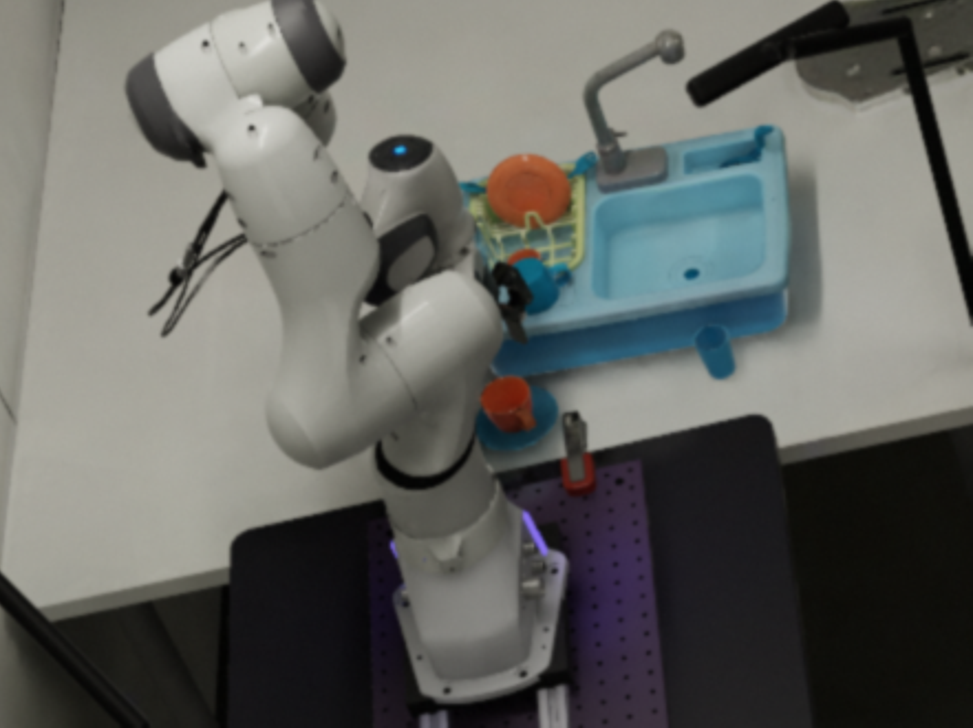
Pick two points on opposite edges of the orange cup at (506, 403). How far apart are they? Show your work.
Physical size ≈ 6.6 cm
Edge pixels: (502, 377), (511, 432)
Size in pixels = √((511 − 502)² + (432 − 377)²) = 56 px
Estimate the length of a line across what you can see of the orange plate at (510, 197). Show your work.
Physical size ≈ 9.7 cm
Edge pixels: (487, 191), (570, 191)
Size in pixels = 570 − 487 = 83 px
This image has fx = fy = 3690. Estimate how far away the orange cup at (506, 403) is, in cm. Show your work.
Distance from the camera = focal length × physical size ÷ size in pixels = 3690 × 6.6 ÷ 56 = 434.9 cm
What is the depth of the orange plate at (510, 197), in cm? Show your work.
Distance from the camera = focal length × physical size ÷ size in pixels = 3690 × 9.7 ÷ 83 = 431.2 cm
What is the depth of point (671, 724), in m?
3.681
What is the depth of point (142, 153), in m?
4.799
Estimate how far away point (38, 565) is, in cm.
430.9
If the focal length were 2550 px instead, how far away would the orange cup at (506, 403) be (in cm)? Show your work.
Distance from the camera = focal length × physical size ÷ size in pixels = 2550 × 6.6 ÷ 56 = 300.5 cm
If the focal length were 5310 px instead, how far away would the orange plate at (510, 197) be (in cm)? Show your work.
Distance from the camera = focal length × physical size ÷ size in pixels = 5310 × 9.7 ÷ 83 = 620.6 cm
